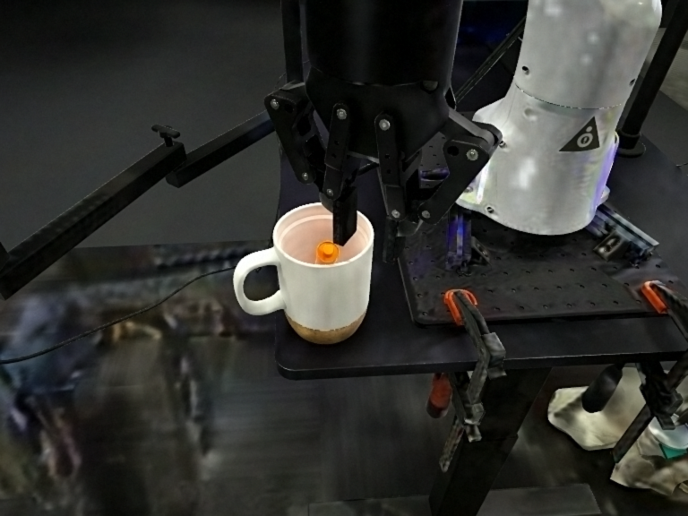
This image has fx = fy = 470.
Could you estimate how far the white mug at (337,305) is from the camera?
42.0 centimeters.
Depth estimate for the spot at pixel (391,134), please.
24.7 centimeters.
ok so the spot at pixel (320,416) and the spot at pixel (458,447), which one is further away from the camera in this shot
The spot at pixel (320,416).
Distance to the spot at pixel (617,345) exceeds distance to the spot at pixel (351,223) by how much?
14.4 centimeters.
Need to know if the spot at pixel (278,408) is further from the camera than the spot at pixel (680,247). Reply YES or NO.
YES.
